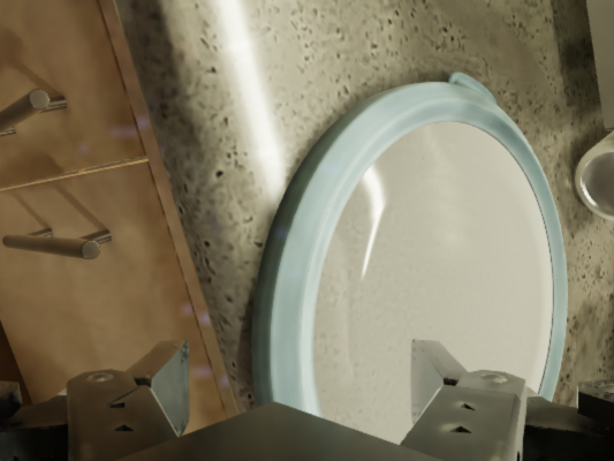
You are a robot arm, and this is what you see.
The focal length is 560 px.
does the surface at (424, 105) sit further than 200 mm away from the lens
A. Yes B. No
A
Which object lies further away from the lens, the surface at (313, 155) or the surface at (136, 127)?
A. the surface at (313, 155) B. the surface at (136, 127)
B
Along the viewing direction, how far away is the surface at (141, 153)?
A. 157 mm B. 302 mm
B
